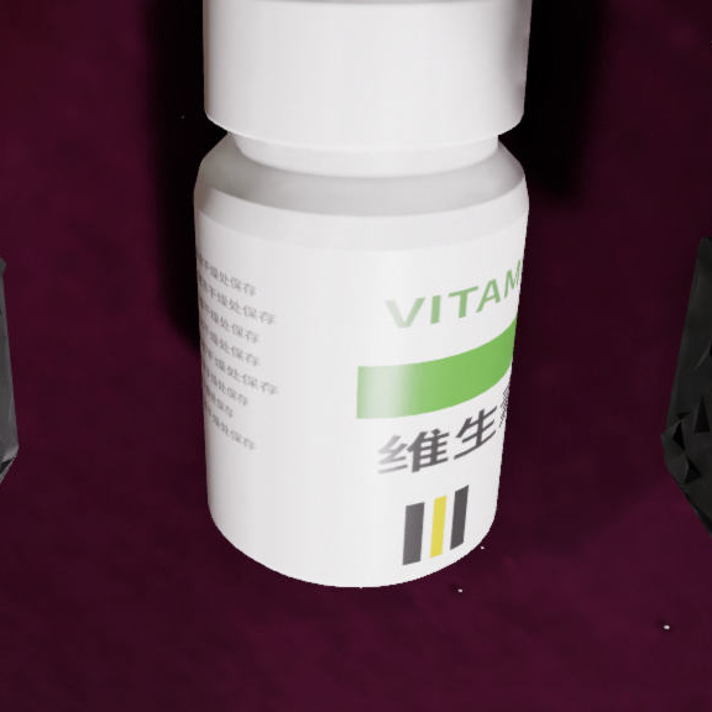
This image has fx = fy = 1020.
the surface at <235, 471> sideways distance from gripper:
0.4 inches to the left
the surface at <187, 135> lateral displacement from the jaws:
0.7 inches to the left
the surface at <165, 208> horizontal offset from tool tip:
0.9 inches to the left
the surface at <165, 208> ahead of fingertips along the gripper's axis:
1.6 inches
the surface at <235, 471> forward separation from fingertips along the gripper's axis:
0.3 inches
the surface at <187, 135> forward offset from the gripper tips along the gripper's axis:
1.5 inches
